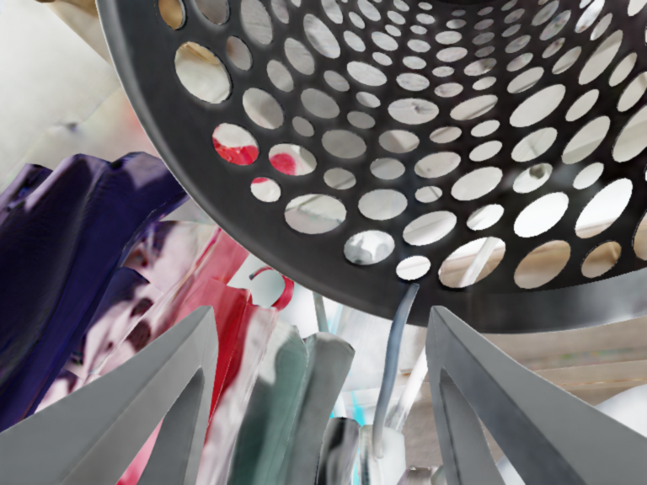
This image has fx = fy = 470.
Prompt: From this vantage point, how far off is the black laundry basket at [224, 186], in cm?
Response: About 36.1cm

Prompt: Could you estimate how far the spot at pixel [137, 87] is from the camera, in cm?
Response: About 28.6cm

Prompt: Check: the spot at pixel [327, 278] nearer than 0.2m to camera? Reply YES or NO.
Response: NO

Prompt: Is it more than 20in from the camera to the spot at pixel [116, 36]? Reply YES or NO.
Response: NO

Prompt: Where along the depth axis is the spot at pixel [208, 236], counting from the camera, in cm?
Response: About 58.2cm

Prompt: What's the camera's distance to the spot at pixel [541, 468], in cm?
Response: About 6.0cm

